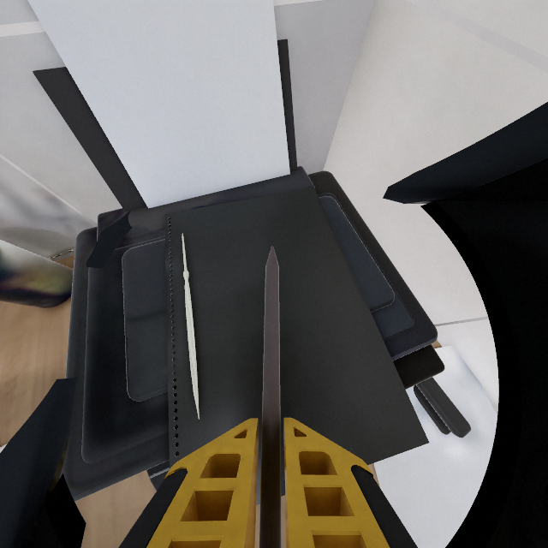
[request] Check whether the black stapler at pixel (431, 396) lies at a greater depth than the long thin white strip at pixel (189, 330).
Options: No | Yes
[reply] Yes
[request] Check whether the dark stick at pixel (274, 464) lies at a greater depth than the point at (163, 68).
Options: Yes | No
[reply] No
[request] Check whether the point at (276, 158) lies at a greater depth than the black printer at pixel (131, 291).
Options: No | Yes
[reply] Yes
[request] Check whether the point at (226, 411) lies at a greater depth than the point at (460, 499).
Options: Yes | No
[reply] No
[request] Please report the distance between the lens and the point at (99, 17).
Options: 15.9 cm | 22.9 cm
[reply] 15.9 cm
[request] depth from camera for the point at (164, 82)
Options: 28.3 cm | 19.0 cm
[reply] 19.0 cm
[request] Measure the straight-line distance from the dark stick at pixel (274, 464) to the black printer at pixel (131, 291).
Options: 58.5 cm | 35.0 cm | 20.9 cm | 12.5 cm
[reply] 20.9 cm
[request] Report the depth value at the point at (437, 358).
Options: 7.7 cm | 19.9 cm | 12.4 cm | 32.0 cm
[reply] 19.9 cm
